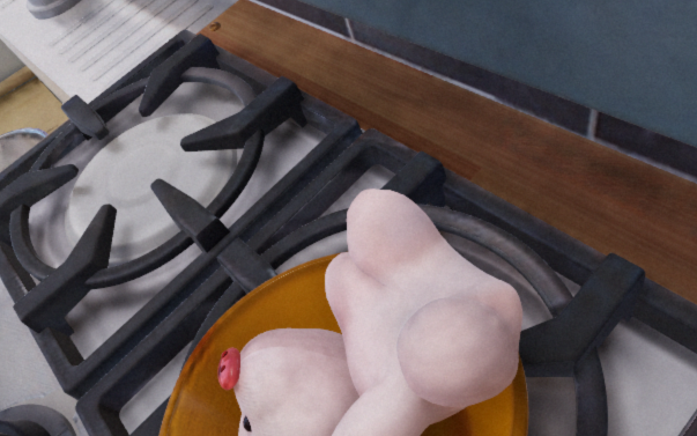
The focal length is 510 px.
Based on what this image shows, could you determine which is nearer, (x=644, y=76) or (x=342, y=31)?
(x=644, y=76)

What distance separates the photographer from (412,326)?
76 mm

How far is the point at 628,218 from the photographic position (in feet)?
0.544

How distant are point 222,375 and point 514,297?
0.056 metres

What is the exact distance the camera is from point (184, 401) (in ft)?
0.387

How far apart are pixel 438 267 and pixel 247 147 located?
0.122 meters

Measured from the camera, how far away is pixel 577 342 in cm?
11.8

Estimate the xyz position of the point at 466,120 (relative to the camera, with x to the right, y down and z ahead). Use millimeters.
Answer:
(48, -39, 210)

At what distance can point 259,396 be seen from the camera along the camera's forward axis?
0.094 metres

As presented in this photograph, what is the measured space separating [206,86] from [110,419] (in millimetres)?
160

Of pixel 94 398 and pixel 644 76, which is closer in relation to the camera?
pixel 644 76

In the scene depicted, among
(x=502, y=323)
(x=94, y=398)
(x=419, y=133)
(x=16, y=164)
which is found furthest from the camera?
(x=16, y=164)

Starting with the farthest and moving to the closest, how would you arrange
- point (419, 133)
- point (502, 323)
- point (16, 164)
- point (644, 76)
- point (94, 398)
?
point (16, 164) > point (419, 133) > point (94, 398) > point (644, 76) > point (502, 323)

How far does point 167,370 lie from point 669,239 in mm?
165

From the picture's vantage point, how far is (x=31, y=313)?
0.175m

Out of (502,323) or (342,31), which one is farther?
(342,31)

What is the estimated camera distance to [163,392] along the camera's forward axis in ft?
0.538

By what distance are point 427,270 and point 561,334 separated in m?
0.046

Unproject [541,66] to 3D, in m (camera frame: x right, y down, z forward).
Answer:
(0.051, -0.040, 0.136)

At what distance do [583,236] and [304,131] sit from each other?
0.115 meters

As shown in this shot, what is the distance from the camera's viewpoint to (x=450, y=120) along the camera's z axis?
21.2 cm

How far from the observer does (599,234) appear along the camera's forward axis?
166mm

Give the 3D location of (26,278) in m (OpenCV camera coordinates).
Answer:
(-0.128, 0.024, 0.205)
